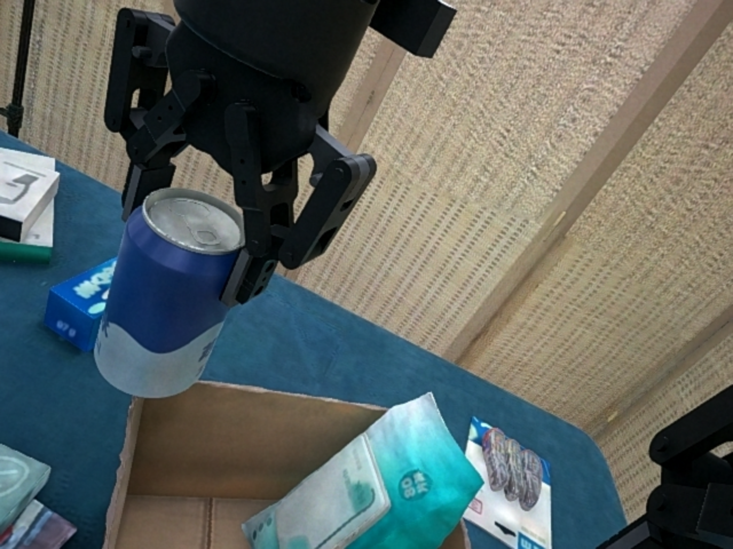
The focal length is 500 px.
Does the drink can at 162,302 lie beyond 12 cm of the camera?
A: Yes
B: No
A
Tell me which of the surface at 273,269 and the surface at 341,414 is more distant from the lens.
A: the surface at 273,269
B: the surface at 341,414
B
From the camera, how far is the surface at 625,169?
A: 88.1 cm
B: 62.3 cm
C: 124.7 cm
A
